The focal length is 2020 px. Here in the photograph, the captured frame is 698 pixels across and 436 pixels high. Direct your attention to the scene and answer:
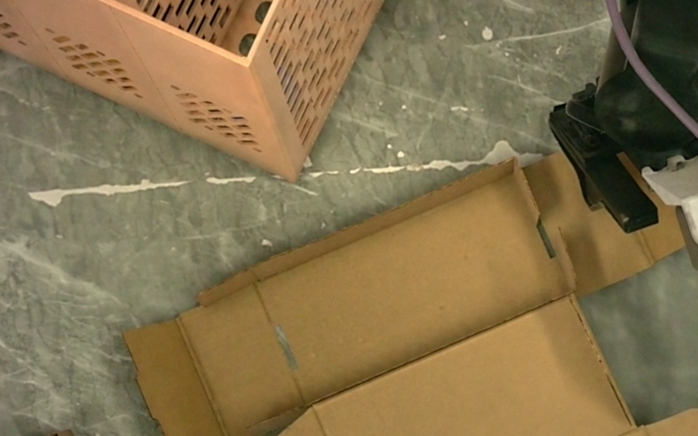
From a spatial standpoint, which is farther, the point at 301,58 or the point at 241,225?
the point at 241,225

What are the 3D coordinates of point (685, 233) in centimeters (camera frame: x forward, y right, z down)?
(109.7, 18.3, 0.8)

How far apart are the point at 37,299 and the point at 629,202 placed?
38.8cm

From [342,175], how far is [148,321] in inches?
6.02

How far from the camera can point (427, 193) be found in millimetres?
1281

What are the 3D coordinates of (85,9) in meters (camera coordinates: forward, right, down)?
(1.069, -0.138, -0.109)

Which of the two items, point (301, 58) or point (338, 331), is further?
point (338, 331)

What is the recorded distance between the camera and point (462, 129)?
4.226 ft

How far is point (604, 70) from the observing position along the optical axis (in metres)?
1.03

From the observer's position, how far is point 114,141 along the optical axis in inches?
51.17

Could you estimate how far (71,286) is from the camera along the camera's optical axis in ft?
4.21

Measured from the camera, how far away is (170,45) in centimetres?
105.7

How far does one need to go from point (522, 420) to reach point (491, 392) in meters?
0.03

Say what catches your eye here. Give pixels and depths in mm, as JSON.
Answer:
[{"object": "orange file organizer rack", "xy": [95, 14], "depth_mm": 1070}]

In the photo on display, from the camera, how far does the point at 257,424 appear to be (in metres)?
1.21

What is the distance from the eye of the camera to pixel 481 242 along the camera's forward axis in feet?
4.16

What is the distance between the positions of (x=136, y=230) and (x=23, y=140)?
94 millimetres
